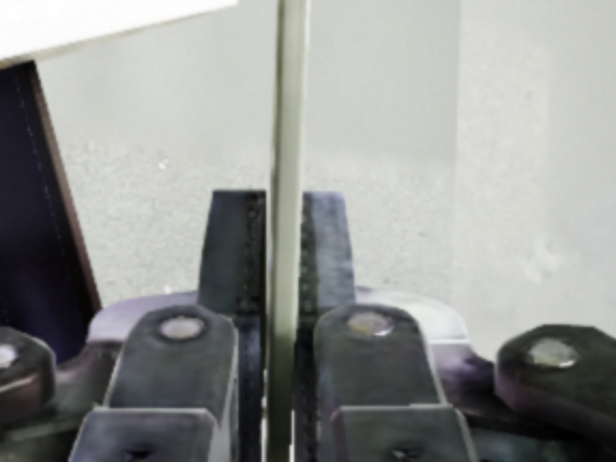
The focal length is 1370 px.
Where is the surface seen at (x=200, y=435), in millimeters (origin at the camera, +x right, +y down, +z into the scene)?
(-9, 18, 119)

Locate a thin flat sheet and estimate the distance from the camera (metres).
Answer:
(284, 213), 0.142 metres

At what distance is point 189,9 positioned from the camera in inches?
14.83

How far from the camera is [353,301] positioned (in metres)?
0.16

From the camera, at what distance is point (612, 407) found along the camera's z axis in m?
0.13

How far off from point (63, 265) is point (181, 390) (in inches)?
11.79

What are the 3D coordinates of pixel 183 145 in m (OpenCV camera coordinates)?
(-0.176, -0.121, 1.932)

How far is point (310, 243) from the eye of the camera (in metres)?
0.17

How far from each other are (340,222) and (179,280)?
174.7cm

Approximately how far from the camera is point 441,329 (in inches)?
6.15

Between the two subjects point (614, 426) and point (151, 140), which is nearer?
point (614, 426)

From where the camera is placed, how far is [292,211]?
0.466ft

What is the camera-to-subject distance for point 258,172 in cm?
202.5

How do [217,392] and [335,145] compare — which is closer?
[217,392]

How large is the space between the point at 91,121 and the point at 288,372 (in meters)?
1.70

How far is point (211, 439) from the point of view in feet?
0.39

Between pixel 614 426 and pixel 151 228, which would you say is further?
pixel 151 228

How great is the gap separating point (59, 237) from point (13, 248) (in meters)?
0.03
